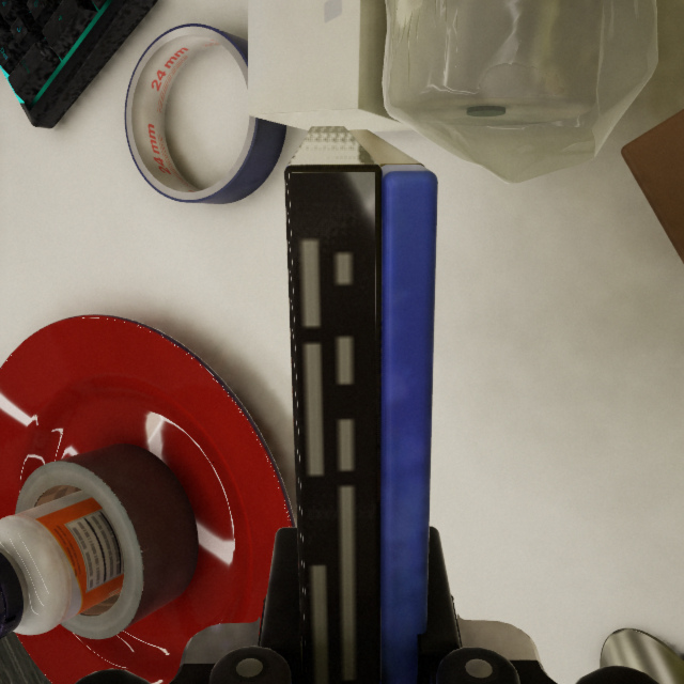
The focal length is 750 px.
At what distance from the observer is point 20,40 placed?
0.421 metres

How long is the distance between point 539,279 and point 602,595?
14.2 centimetres

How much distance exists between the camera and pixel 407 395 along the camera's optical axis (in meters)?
0.107

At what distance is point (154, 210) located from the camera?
1.405 ft

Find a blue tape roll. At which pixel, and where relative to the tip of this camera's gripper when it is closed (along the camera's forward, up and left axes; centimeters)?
(235, 185), offset (21.8, 12.5, 5.6)

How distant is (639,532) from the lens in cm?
31.9

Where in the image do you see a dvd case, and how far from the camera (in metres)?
(366, 270), 0.102 metres

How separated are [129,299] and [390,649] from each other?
0.360 m

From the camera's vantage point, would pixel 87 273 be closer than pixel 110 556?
No

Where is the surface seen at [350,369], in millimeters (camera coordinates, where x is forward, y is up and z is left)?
(106, -4, -1)

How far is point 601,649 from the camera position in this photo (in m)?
0.334

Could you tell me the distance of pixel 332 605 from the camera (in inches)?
4.64

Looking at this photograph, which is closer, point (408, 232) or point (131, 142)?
point (408, 232)

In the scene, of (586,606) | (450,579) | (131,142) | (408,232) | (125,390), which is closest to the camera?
(408,232)

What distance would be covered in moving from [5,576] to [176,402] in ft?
0.398

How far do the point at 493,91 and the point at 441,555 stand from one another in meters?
0.172

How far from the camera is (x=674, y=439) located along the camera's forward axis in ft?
1.008

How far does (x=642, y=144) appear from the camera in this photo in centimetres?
20.1

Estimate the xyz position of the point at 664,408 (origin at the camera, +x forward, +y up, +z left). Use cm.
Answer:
(30.8, -2.7, -13.2)

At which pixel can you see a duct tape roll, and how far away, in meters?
[145, 532], 0.403 meters
